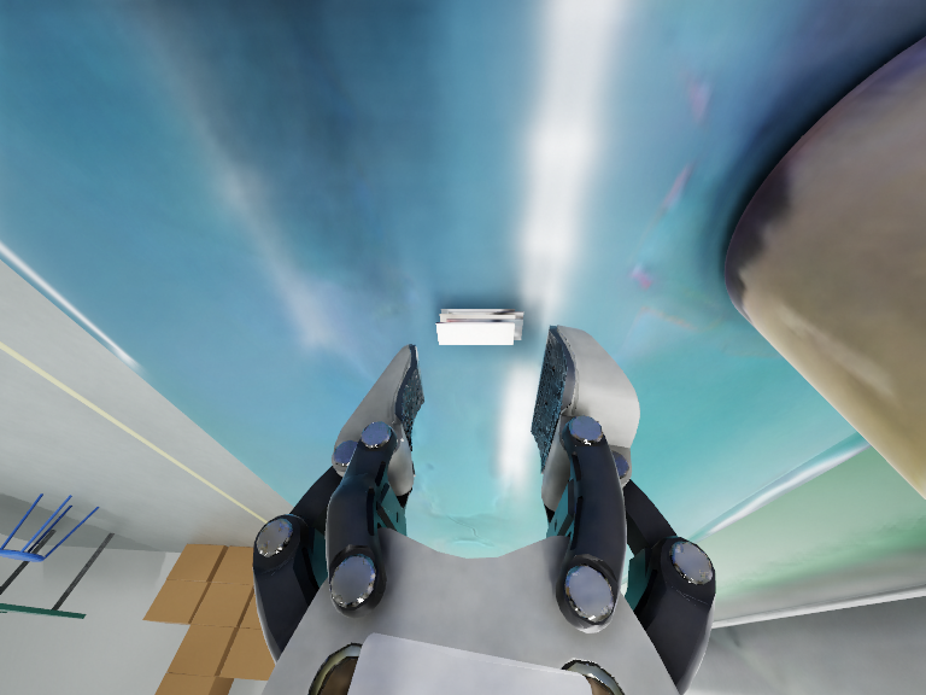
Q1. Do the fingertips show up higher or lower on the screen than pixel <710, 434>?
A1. In the image, the fingertips appear higher than pixel <710, 434>.

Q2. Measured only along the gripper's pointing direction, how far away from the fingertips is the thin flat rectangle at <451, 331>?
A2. 0.007 metres in the pointing direction.

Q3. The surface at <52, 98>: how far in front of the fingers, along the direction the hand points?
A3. 0.021 metres from the fingertips.

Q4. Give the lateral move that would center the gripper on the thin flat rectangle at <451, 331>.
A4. Looks like 0.013 metres to the left.

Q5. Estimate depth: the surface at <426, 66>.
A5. Close to 0.086 metres.

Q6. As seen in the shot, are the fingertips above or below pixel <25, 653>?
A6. The fingertips appear above pixel <25, 653> in the shot.

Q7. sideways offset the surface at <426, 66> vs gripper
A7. From here, 0.018 metres to the left.

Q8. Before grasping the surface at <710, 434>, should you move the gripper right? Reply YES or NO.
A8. YES

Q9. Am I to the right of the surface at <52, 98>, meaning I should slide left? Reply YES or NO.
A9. YES

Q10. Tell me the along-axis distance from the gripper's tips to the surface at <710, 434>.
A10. About 0.020 metres.

